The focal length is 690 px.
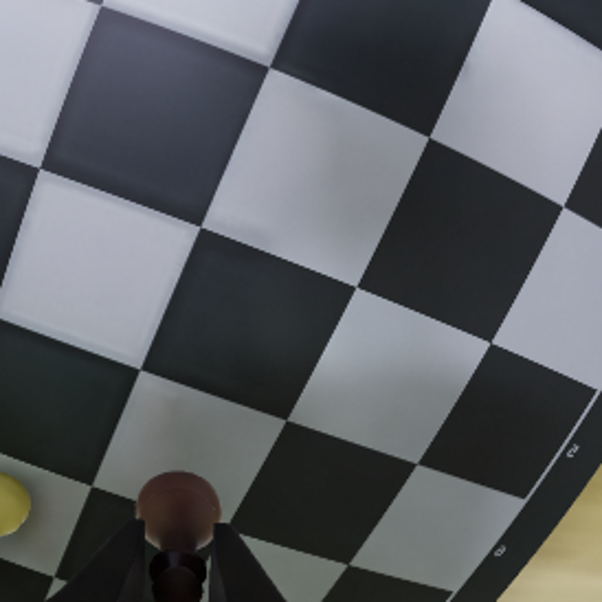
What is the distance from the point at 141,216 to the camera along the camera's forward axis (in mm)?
141

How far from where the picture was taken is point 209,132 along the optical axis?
13.7 cm

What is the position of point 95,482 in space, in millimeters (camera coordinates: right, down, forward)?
(-51, 46, 163)

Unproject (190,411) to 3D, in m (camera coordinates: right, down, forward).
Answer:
(-0.026, 0.026, 0.159)

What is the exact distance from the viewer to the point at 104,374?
15.3 cm

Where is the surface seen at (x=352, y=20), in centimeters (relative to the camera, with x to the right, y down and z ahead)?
(1.2, -5.7, 13.2)

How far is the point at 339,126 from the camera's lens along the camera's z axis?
0.457ft

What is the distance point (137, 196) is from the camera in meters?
0.140

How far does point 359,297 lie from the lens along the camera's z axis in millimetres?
153

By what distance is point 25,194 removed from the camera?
0.448 feet

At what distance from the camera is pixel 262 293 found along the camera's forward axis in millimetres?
150

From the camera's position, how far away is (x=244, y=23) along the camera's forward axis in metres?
0.130

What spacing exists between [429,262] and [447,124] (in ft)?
0.101

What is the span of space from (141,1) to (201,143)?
0.105 feet
